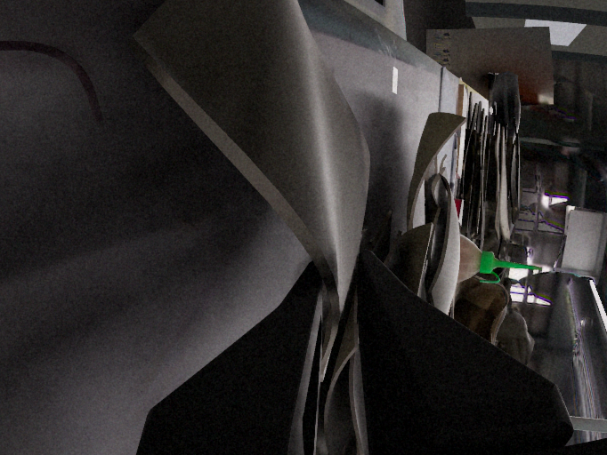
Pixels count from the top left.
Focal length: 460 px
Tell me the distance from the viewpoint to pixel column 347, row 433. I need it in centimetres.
28.4 centimetres or so.

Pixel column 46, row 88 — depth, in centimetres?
About 8.5 centimetres.

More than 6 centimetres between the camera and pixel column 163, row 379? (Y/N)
Y

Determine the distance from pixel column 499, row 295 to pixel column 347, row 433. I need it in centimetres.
Close to 86.0 centimetres.

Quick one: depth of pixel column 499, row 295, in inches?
It's about 40.1 inches away.

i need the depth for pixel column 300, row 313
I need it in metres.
About 0.087 metres.

